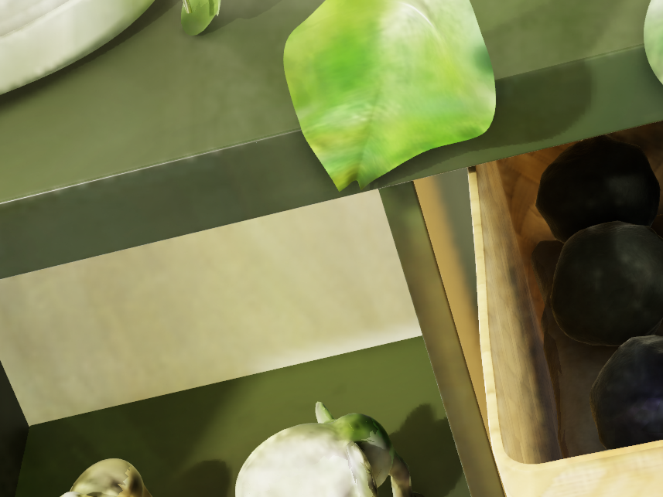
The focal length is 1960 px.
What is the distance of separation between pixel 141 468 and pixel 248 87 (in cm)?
49.2

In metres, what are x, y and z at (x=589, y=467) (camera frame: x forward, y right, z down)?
(0.694, 0.092, 0.078)

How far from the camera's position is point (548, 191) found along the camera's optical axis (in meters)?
0.961

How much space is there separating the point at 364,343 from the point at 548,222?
0.429 meters

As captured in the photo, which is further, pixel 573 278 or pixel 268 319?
pixel 268 319

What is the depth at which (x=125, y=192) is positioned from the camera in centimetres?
85.6

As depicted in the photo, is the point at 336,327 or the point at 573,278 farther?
the point at 336,327

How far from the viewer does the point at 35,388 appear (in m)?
1.402

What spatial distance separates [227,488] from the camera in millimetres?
1273

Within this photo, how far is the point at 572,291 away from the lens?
35.37 inches

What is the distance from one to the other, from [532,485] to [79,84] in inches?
13.77

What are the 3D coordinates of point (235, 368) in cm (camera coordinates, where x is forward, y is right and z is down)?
(139.5, -6.8, 8.5)

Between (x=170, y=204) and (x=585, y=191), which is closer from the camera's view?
(x=170, y=204)

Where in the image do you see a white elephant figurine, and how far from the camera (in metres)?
(331,489), 1.136 metres

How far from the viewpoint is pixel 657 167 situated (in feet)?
3.335

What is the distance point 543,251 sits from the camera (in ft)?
3.348

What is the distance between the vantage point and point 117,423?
1.372m

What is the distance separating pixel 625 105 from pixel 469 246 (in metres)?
0.296

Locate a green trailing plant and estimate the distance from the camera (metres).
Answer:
(369, 76), 0.791 metres
